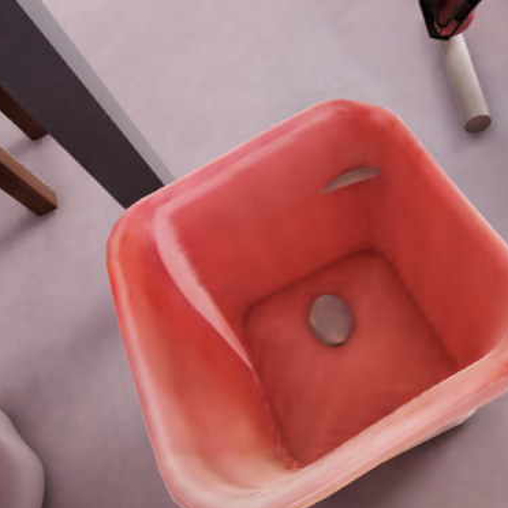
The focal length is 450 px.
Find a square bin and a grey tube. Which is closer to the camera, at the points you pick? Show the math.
Square bin: at (314, 191), depth ≈ 33.6 cm
Grey tube: at (471, 93), depth ≈ 46.5 cm
Comparison: 33.6 < 46.5
Closer to the camera: square bin
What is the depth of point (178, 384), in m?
0.26
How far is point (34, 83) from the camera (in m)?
0.28
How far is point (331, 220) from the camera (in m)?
0.37
